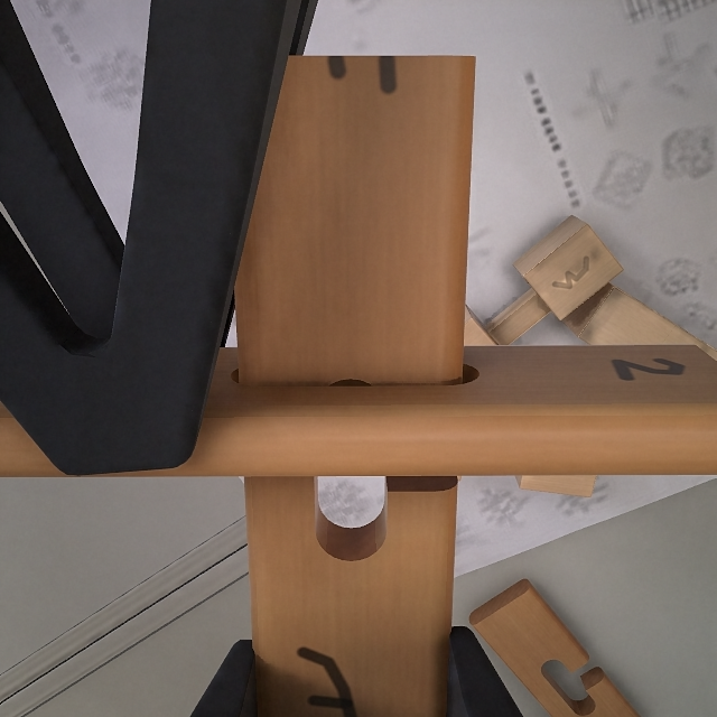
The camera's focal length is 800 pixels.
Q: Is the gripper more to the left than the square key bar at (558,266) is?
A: yes
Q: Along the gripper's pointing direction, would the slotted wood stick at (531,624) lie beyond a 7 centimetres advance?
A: yes
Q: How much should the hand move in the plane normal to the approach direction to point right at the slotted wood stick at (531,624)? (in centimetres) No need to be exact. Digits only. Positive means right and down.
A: (+7, +14)
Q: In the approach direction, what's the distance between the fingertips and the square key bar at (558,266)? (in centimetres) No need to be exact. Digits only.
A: 15
